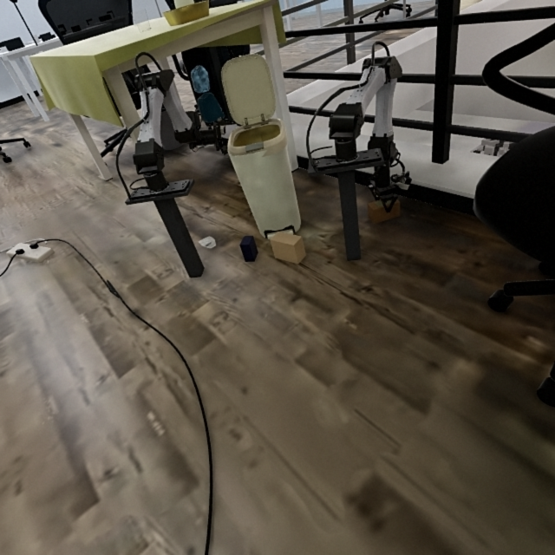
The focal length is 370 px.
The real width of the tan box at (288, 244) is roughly 0.13 meters.
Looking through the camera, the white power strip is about 1.83 meters away.
